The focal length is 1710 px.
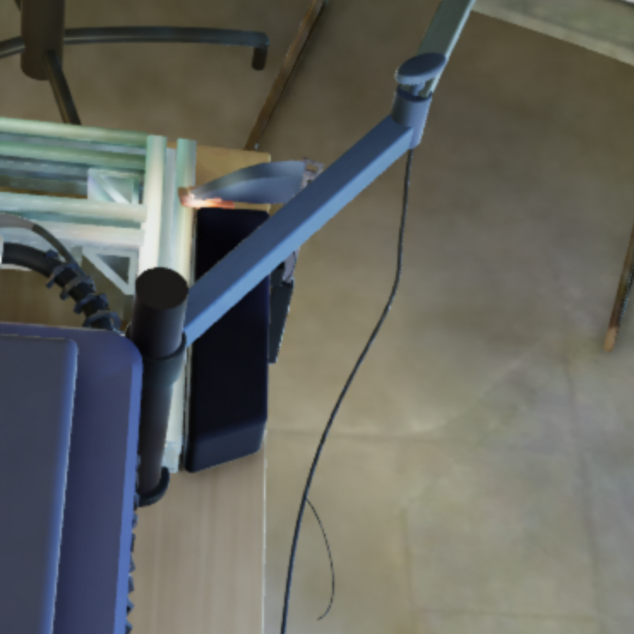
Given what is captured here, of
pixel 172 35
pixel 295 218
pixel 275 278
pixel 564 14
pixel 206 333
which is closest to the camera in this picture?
pixel 295 218

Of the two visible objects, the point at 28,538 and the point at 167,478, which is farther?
the point at 167,478

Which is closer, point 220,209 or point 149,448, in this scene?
point 149,448

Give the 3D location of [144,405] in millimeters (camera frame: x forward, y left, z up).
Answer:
(1056, 107, -55)

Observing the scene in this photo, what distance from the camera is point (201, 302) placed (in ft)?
3.422

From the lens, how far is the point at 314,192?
110.9 cm

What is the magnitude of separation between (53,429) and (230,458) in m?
0.263

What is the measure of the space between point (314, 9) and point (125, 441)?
3.827 ft

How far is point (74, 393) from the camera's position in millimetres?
972

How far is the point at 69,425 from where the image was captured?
3.044ft

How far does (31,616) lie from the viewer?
2.801 ft

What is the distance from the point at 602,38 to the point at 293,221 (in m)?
0.878

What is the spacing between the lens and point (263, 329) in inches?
46.94

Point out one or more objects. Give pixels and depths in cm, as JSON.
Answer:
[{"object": "chair", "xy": [569, 11], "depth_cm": 187.4}]

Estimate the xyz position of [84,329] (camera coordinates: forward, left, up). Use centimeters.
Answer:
(100.0, 13.6, -0.8)

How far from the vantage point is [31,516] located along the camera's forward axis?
0.887 meters

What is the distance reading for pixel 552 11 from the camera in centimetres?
187.3
